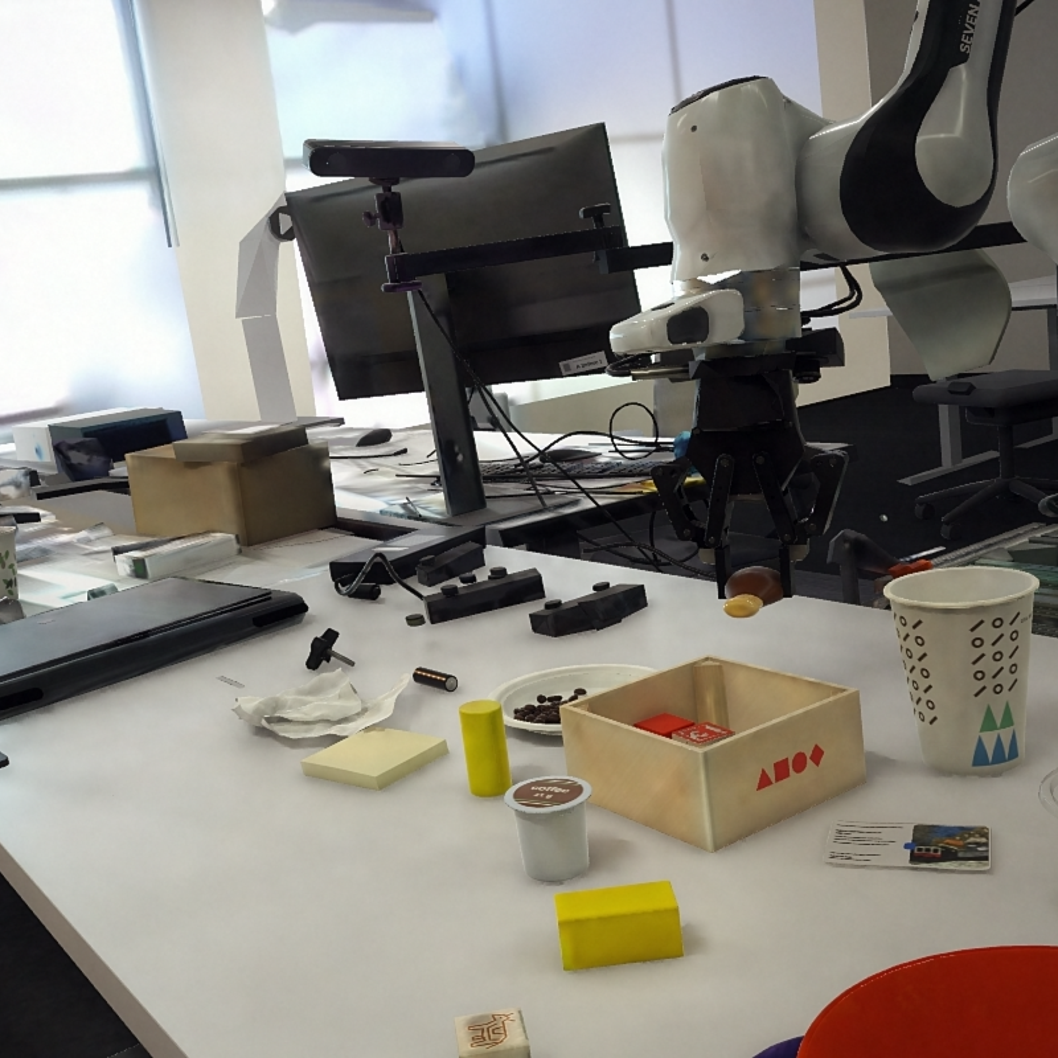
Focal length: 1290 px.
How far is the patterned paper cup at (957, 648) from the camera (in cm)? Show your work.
Real size ≈ 13.4 cm
Edges: (951, 773), (962, 567)
Apparent size = √((962 - 951)² + (773 - 567)²) = 206 px
Distance = focal length × real size / apparent size = 1290 × 13.4 / 206 = 83.9 cm
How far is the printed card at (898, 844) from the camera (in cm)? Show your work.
Real size ≈ 8.6 cm
Edges: (826, 841), (991, 848)
Apparent size = √((991 - 826)² + (848 - 841)²) = 165 px
Distance = focal length × real size / apparent size = 1290 × 8.6 / 165 = 67.2 cm
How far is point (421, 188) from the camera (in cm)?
190.9
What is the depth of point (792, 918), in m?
0.654
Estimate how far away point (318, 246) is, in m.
2.041
